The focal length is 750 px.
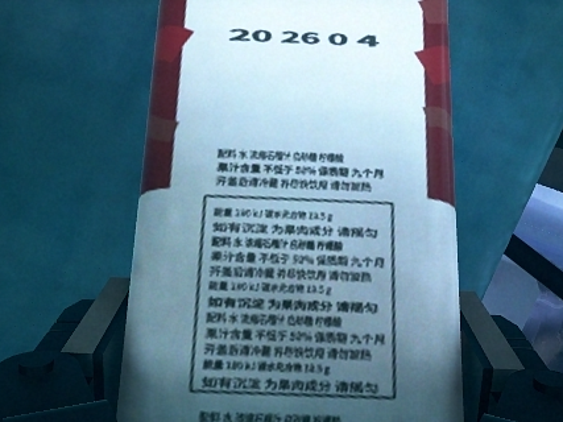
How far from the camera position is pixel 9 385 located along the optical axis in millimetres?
105

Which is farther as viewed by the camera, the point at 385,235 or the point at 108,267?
the point at 108,267

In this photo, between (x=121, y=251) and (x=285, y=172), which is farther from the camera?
(x=121, y=251)

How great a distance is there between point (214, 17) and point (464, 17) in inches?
5.09

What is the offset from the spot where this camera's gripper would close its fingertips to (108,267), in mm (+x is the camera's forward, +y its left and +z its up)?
(78, 55, 8)

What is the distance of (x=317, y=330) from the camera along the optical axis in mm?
124

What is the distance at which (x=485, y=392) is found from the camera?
11.8cm

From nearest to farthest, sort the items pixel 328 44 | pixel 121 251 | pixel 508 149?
pixel 328 44
pixel 121 251
pixel 508 149

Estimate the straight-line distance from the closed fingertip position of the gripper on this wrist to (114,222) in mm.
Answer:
94

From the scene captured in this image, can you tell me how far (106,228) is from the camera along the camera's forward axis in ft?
0.749

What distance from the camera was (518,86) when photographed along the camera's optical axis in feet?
0.847

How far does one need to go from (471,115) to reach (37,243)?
0.146m

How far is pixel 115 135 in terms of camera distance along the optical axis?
0.729 ft

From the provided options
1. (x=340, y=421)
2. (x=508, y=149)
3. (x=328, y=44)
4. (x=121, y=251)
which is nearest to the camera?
(x=340, y=421)

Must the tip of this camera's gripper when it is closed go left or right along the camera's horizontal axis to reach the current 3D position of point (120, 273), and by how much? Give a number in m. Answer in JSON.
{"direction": "left", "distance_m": 0.051}

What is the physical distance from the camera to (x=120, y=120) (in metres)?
0.222

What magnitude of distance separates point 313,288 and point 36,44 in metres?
0.126

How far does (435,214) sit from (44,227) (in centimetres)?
13.3

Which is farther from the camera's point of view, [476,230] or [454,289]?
[476,230]

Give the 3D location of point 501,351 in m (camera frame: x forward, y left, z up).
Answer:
(0.123, -0.036, -0.023)

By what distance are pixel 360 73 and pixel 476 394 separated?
0.060 metres

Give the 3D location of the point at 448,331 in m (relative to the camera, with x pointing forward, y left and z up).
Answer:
(0.126, -0.028, -0.020)

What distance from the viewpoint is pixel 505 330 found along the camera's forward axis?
14.1 centimetres

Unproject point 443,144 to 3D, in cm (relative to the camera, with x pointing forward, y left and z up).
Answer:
(13.7, -3.0, 1.2)

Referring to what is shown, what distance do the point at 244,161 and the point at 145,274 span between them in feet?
0.085

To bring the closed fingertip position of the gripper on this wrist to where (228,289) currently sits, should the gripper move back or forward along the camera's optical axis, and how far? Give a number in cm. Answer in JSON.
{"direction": "back", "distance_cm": 2.8}

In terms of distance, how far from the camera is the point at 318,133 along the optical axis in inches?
5.31
